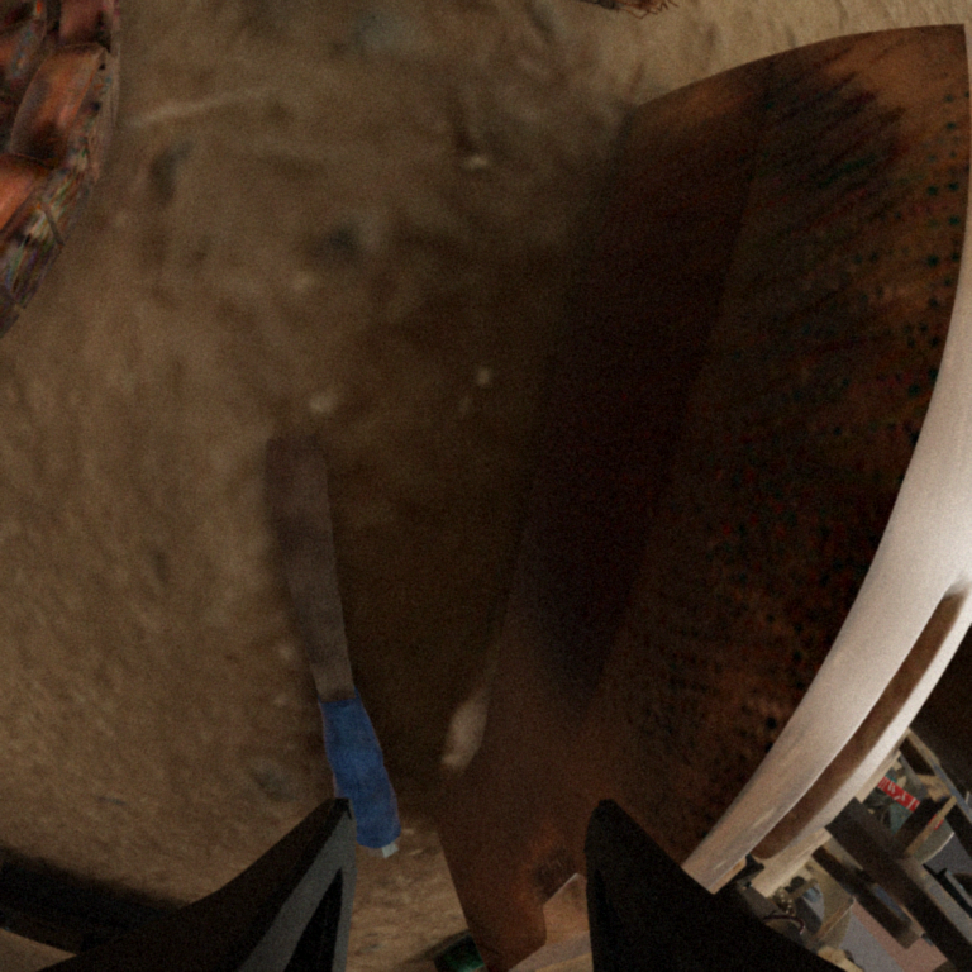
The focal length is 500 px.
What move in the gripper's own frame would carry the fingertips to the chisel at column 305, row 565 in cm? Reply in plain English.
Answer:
5.4 cm to the left, 2.4 cm up and 7.6 cm forward from the fingertips.
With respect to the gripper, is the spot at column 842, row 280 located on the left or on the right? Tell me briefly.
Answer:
From what I can see, right.
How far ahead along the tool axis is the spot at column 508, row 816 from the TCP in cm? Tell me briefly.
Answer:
8.2 cm along the approach axis.
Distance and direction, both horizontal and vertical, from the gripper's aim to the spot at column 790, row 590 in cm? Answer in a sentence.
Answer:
The offset is 5.8 cm to the right and 4.8 cm up.
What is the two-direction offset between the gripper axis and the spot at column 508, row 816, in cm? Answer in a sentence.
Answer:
Aligning the claw with the spot at column 508, row 816 in the gripper's own frame takes 1.3 cm to the right and 9.9 cm down.
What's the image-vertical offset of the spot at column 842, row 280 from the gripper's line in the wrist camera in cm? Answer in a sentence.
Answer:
Go 10.4 cm up.
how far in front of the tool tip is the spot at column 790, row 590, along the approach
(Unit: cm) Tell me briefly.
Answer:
Around 0.7 cm forward.
